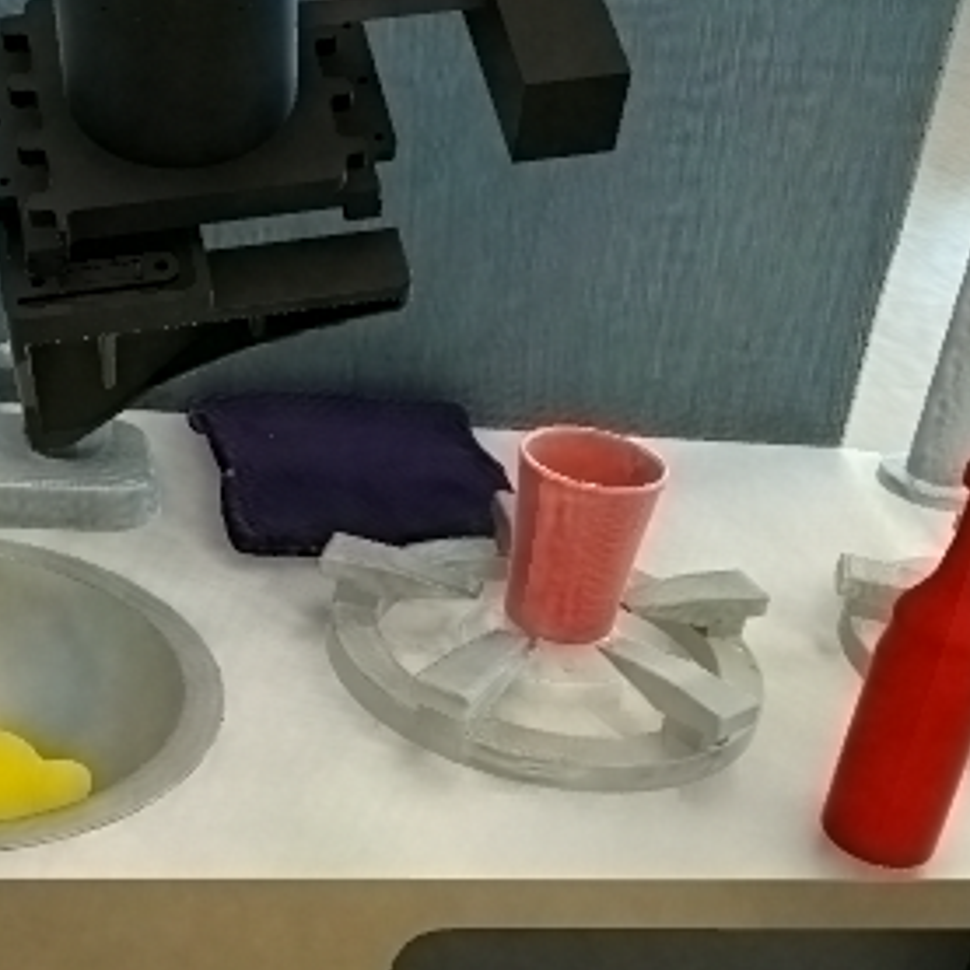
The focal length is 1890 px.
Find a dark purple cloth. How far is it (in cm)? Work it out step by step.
Pixel: (421, 470)
Endpoints: (220, 472), (504, 472)
Apparent size = 504 - 220 = 284 px
Physical size ≈ 10.3 cm
Distance from the camera = focal length * physical size / apparent size = 1890 * 10.3 / 284 = 68.5 cm
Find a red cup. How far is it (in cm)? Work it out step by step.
Pixel: (572, 523)
Endpoints: (534, 636), (603, 431)
Apparent size = sqrt((603 - 534)^2 + (636 - 431)^2) = 216 px
Physical size ≈ 6.5 cm
Distance from the camera = focal length * physical size / apparent size = 1890 * 6.5 / 216 = 56.9 cm
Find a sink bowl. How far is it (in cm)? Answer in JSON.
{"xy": [138, 688], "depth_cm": 55.7}
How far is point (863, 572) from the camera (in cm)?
60.0
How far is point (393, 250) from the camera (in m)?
0.471
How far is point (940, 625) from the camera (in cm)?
46.7
